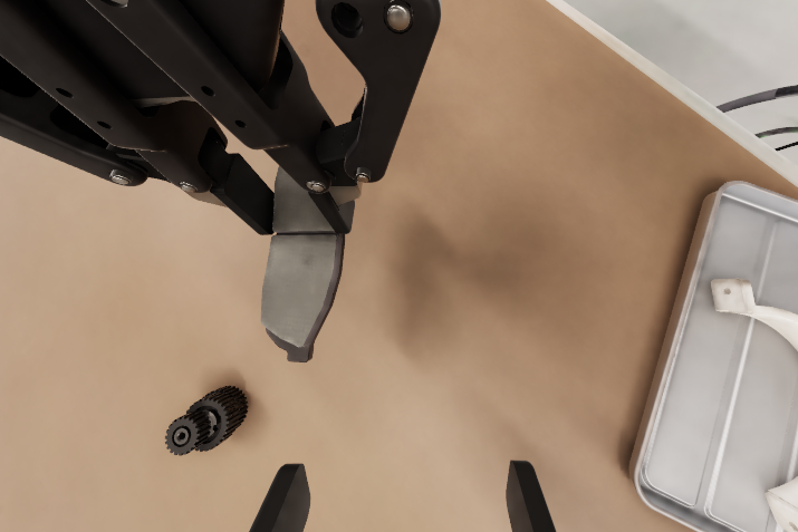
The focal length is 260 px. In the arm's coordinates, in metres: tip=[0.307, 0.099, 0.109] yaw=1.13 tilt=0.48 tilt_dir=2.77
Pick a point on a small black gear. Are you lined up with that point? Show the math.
Small black gear: pixel (193, 423)
Spot straight below the gripper: (424, 369)
Offset right in the picture ≈ -0.145 m
Offset up in the picture ≈ -0.024 m
Picture right, in the arm's axes = (cos(yaw), sin(yaw)) = (cos(1.13), sin(1.13)) = (0.427, 0.904)
Picture up, in the arm's axes = (-sin(yaw), cos(yaw)) = (-0.904, 0.427)
Move = offset right × picture right + offset up × picture up = -0.145 × (0.427, 0.904) + (-0.024) × (-0.904, 0.427) = (-0.040, -0.141) m
Goal = tip + move = (0.307, 0.099) + (-0.040, -0.141) = (0.267, -0.042) m
Length of the move = √((-0.040)² + (-0.141)²) = 0.147 m
Lined up (within 0.02 m)? 0.147 ≥ 0.02, so no
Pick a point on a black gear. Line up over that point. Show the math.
Black gear: pixel (221, 424)
Spot straight below the gripper: (424, 369)
Offset right in the picture ≈ -0.134 m
Offset up in the picture ≈ -0.029 m
Picture right, in the arm's axes = (cos(yaw), sin(yaw)) = (cos(1.13), sin(1.13)) = (0.427, 0.904)
Picture up, in the arm's axes = (-sin(yaw), cos(yaw)) = (-0.904, 0.427)
Move = offset right × picture right + offset up × picture up = -0.134 × (0.427, 0.904) + (-0.029) × (-0.904, 0.427) = (-0.031, -0.134) m
Goal = tip + move = (0.307, 0.099) + (-0.031, -0.134) = (0.276, -0.035) m
Length of the move = √((-0.031)² + (-0.134)²) = 0.138 m
Lined up to begin with (within 0.02 m)? 0.138 ≥ 0.02, so no
